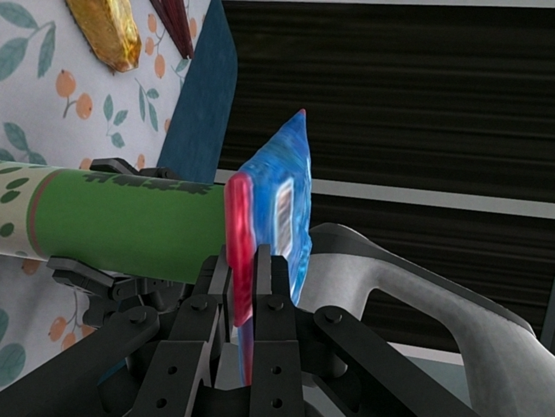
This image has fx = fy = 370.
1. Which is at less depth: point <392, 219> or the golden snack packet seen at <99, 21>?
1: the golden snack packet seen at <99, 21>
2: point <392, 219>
1
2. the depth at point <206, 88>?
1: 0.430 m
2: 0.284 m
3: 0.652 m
3
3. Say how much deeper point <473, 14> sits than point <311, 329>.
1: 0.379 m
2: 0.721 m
2
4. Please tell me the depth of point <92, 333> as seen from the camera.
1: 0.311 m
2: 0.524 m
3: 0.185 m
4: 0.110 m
4
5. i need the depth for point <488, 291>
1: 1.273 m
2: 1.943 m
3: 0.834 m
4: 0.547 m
1
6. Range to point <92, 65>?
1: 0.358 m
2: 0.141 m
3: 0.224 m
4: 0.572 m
1
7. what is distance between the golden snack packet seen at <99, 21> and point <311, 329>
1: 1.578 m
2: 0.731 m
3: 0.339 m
3
